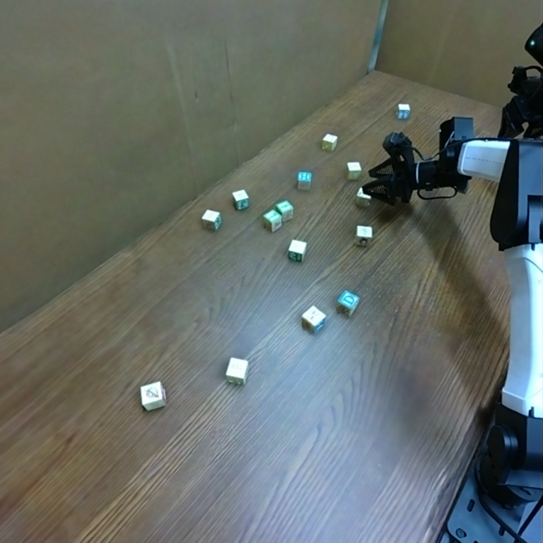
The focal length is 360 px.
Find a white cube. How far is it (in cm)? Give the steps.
Pixel: (240, 377)
Edges: (234, 383), (240, 359)
Span in pixels = sqrt((240 - 234)^2 + (383 - 359)^2) = 25 px
Real span: about 3.9 cm
Depth = focal length * real span / span in pixels = 360 * 3.9 / 25 = 56.2 cm
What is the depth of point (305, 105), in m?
1.08
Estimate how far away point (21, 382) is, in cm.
60.9
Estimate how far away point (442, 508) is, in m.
0.49
